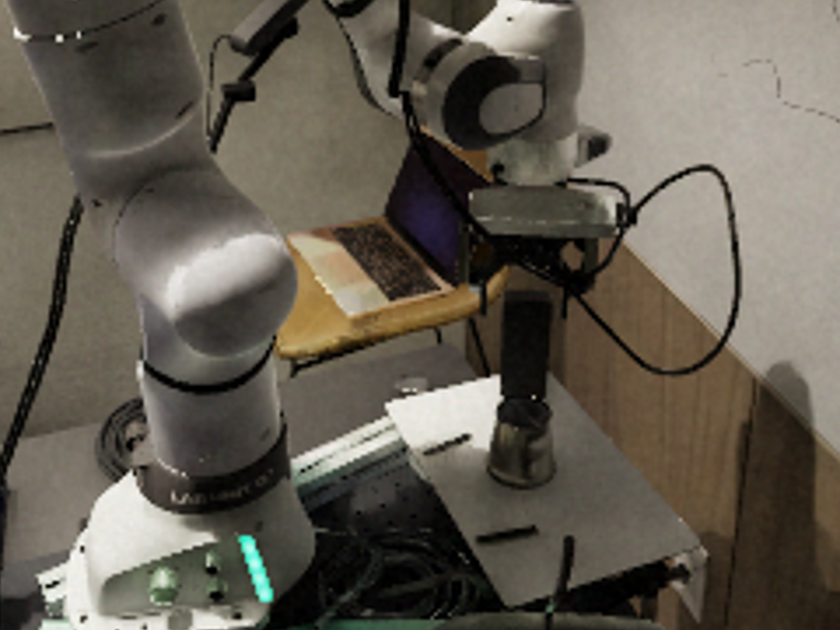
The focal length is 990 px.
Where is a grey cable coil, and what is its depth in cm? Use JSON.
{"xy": [351, 554], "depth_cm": 95.7}
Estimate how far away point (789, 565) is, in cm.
128.0
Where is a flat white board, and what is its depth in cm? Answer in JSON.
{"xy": [621, 523], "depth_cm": 92.9}
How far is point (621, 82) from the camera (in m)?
1.50
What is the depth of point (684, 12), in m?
1.29
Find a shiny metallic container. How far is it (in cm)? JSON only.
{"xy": [516, 442], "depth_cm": 95.9}
